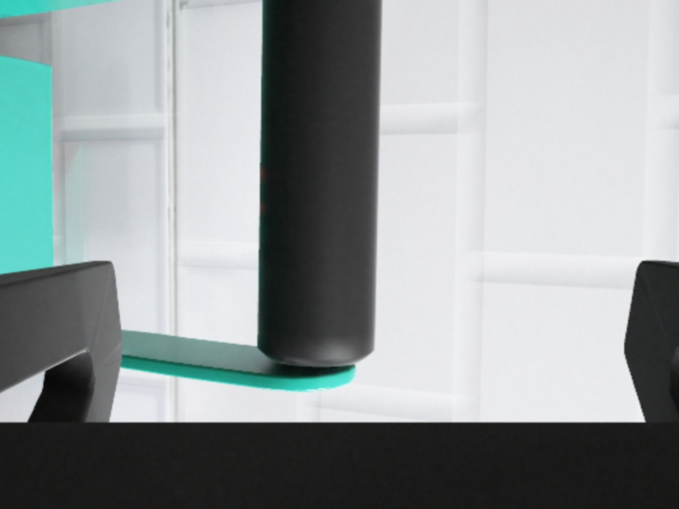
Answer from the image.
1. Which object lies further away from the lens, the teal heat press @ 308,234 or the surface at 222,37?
surface at 222,37
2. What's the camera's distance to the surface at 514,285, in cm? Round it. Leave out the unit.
44
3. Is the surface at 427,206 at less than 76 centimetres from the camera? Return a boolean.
true
